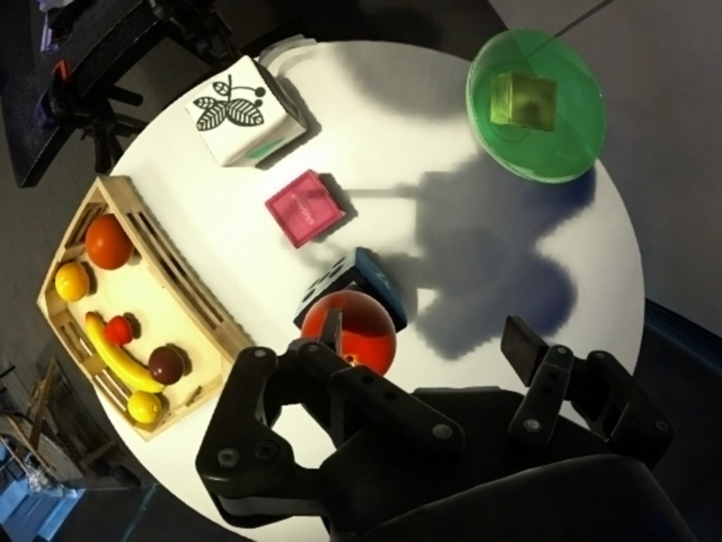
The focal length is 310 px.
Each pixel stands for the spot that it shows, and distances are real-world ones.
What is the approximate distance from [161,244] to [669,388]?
132.3 centimetres

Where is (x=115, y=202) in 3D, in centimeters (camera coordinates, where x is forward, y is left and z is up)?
(28.1, 28.4, 7.9)

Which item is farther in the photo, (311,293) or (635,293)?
(635,293)

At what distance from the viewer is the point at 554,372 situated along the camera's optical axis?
0.287 ft

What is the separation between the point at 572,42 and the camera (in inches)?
24.28

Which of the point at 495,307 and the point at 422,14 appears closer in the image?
the point at 495,307

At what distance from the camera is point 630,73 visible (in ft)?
1.614

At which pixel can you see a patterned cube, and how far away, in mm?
(253,106), 230 mm

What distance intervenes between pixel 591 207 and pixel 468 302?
209mm

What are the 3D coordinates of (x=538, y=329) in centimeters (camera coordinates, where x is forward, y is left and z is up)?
(36.8, -23.6, -7.7)

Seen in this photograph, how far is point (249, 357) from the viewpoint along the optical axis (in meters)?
0.101

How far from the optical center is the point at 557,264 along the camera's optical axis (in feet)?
1.131

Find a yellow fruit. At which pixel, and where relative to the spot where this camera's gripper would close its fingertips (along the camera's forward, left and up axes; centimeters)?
(72,286), offset (14.3, 44.0, 0.4)

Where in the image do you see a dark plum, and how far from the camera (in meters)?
(163, 369), 0.339 meters

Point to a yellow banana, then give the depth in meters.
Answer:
(111, 349), 0.357 meters

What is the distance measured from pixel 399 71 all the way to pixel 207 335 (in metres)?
0.359

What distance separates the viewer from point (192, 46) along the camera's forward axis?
581 millimetres

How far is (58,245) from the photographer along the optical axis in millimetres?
1104

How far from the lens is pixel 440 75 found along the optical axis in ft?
0.954

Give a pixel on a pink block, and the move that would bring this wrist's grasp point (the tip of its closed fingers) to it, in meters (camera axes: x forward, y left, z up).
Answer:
[308, 212], offset (0.114, 0.082, 0.079)

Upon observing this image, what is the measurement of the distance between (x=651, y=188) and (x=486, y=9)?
34.38 inches

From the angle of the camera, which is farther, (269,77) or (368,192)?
(368,192)

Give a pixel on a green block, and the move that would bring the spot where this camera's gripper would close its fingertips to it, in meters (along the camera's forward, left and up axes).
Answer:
[513, 110], offset (0.079, -0.111, 0.178)
